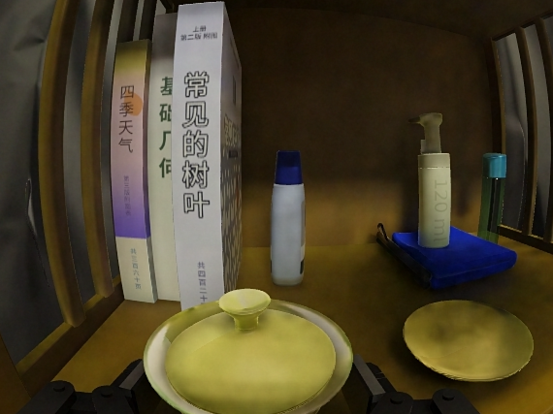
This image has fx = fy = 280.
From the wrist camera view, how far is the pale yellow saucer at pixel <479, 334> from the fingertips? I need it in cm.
16.1 centimeters.
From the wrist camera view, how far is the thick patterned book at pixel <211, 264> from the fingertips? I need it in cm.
8.7 centimeters.
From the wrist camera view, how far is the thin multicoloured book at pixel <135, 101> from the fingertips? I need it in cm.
21.1 centimeters.
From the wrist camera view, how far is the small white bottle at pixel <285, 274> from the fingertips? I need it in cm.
15.4 centimeters.
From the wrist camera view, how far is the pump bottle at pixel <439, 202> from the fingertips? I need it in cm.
31.1 centimeters.
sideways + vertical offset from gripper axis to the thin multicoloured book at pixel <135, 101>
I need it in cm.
Left by 10.2 centimeters, up by 16.8 centimeters.
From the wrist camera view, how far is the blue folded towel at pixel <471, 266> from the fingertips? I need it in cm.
24.8 centimeters.
